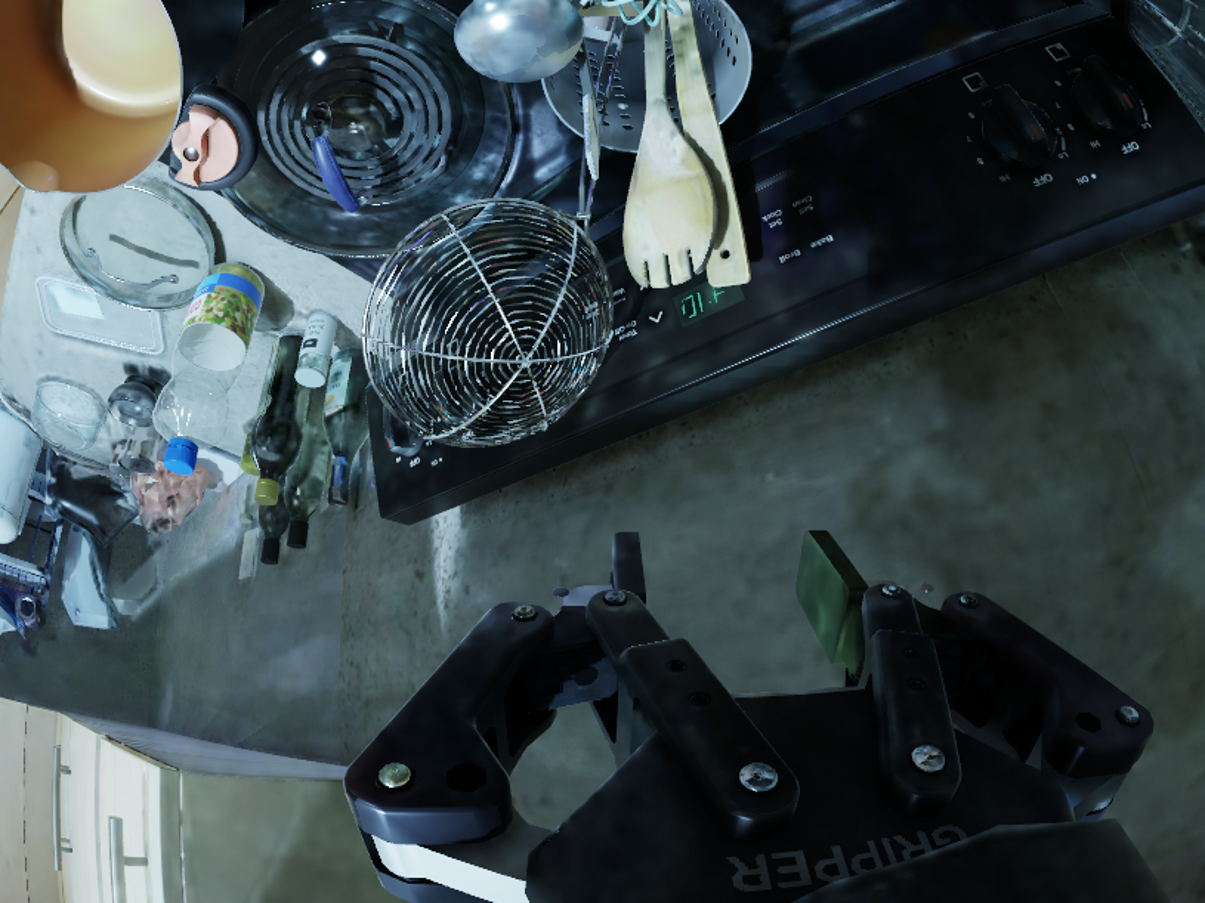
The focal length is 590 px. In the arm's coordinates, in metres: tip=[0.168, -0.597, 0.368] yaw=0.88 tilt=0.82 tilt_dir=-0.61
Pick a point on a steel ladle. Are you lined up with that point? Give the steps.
Steel ladle: at (518, 28)
Spot straight below the gripper: (610, 40)
Error right in the image ≈ -0.053 m
Error up in the image ≈ 0.056 m
Image right, in the arm's axes = (cos(yaw), sin(yaw)) = (cos(0.88), sin(0.88)) = (0.637, 0.771)
Image up, in the arm's axes = (-sin(yaw), cos(yaw)) = (-0.771, 0.637)
Move = error right * image right + error up * image up = -0.053 * (0.637, 0.771) + 0.056 * (-0.771, 0.637) = (-0.077, -0.005) m
Target = tip + move = (0.168, -0.597) + (-0.077, -0.005) = (0.091, -0.602) m
Distance to move = sqrt((-0.077)^2 + (-0.005)^2) = 0.077 m
Lined up (within 0.02 m)? 0.077 >= 0.02, so no
